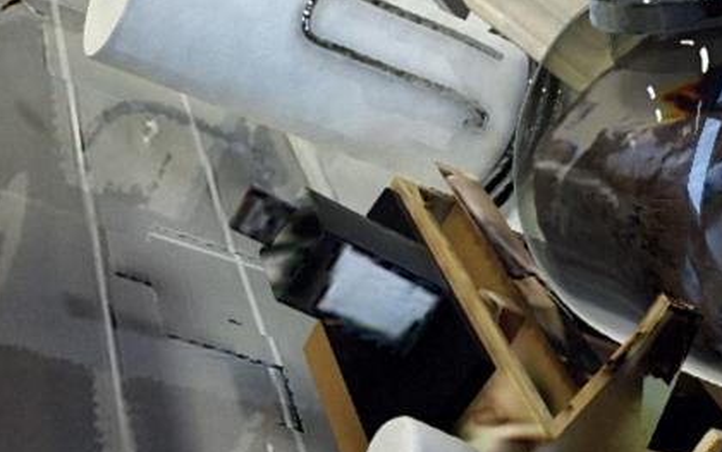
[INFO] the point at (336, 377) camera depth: 0.764m
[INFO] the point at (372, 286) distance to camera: 0.639m
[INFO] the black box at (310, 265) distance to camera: 0.625m
